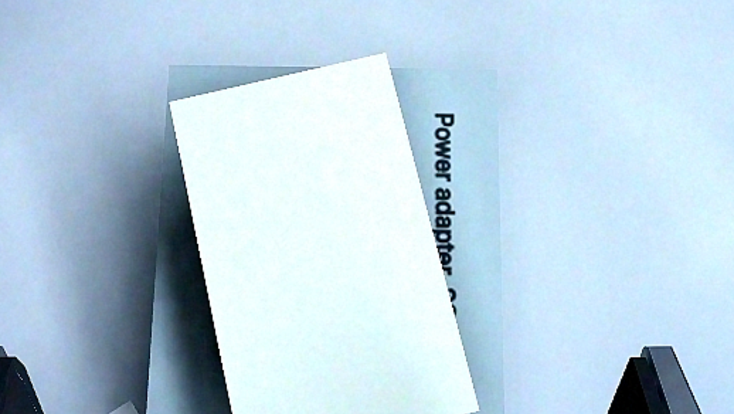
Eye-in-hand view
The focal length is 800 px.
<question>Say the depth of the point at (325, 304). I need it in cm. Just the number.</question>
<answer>16.5</answer>
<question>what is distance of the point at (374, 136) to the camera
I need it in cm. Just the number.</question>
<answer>17.1</answer>
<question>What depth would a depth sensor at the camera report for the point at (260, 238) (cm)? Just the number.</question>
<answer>16.7</answer>
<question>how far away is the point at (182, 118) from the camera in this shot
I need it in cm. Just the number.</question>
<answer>17.1</answer>
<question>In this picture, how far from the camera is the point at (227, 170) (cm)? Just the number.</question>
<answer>16.9</answer>
